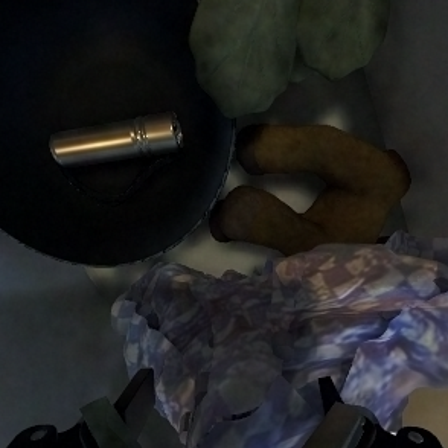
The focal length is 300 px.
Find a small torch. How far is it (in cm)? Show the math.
Location: (84, 144)
Endpoints: (62, 174), (182, 151)
Span in the image = sqrt((182 - 62)^2 + (174 - 151)^2) = 122 px
Actual span: about 9.1 cm
Depth = focal length * actual span / span in the image = 300 * 9.1 / 122 = 22.4 cm
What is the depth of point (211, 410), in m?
0.12
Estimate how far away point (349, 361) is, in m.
0.16
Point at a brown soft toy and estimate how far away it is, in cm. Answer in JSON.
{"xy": [361, 169], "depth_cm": 18.8}
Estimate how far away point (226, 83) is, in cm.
13.9
